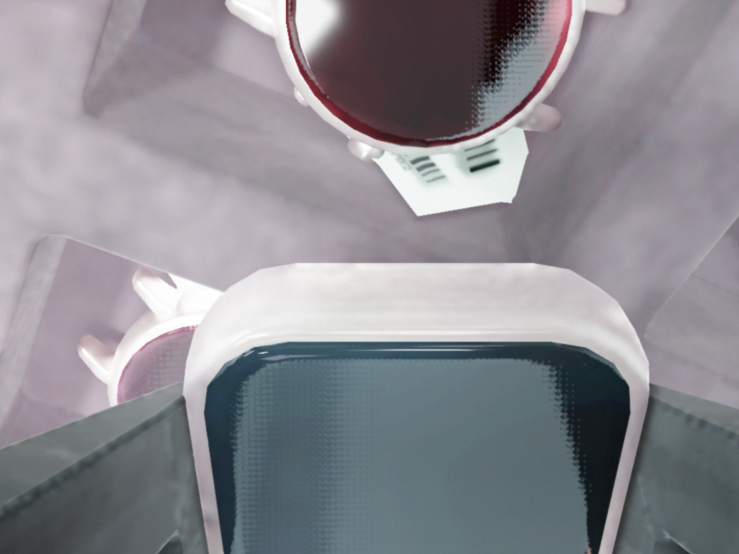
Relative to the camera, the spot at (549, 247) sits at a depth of 0.113 m.
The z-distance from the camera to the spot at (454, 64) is 0.113 m.
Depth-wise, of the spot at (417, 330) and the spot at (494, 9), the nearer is the spot at (417, 330).
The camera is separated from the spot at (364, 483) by 0.071 m.
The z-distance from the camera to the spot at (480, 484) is 0.071 m.
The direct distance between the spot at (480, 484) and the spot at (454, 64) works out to 0.061 m.
